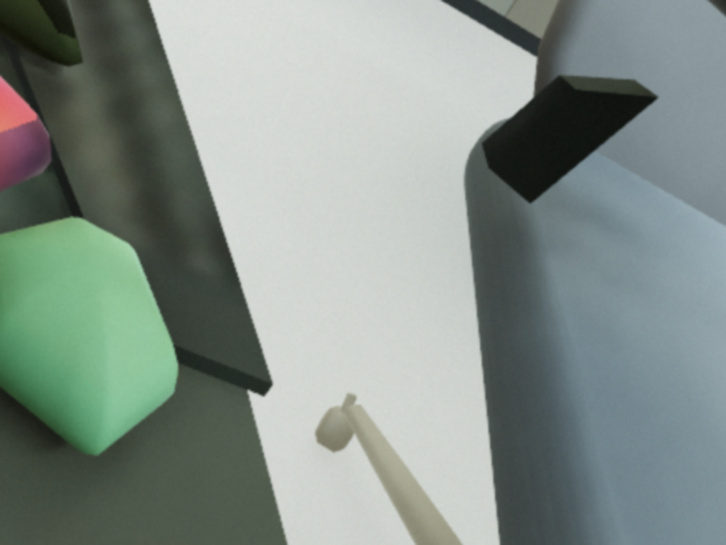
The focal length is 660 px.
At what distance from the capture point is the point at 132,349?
0.103 m

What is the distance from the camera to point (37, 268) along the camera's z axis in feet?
0.338

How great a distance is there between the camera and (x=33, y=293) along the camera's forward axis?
0.330 ft

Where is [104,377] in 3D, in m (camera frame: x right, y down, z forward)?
(-0.039, 0.016, 0.099)

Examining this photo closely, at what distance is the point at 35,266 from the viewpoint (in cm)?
10.3

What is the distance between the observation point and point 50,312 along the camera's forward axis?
0.328 ft

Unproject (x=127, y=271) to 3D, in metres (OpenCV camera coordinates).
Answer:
(-0.040, 0.000, 0.110)

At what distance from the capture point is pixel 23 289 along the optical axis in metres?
0.101

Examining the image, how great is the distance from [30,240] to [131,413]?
32mm

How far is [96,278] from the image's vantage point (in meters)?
0.104

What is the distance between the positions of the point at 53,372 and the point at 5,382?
0.011 metres

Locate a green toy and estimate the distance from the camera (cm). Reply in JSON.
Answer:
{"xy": [63, 350], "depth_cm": 9.9}

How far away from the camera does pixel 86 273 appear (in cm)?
10.4
